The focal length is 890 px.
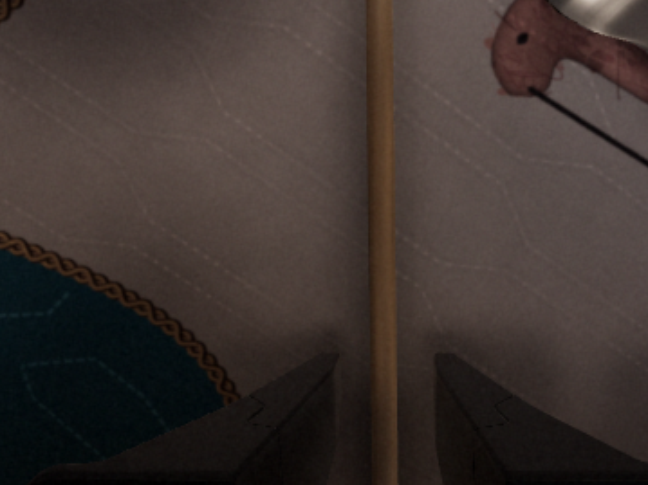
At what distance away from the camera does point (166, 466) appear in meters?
0.120

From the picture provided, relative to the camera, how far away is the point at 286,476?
14.1cm

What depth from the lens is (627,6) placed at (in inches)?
7.32

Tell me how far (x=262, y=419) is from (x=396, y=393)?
0.084 meters

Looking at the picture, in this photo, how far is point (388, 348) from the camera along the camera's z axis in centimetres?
21.4

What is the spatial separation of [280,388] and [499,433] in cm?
4.4

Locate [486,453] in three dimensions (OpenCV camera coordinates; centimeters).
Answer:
(2.3, 3.0, 12.4)

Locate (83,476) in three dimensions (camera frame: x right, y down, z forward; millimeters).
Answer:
(-30, 30, 118)

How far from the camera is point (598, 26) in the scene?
188mm

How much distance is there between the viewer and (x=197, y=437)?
5.19 inches

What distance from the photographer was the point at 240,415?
0.466 ft

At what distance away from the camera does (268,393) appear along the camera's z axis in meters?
0.155
